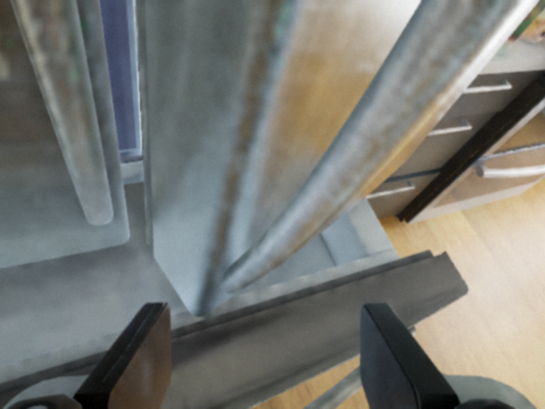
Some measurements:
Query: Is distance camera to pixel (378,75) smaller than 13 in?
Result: Yes
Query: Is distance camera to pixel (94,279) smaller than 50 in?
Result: Yes
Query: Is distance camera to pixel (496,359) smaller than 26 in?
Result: No
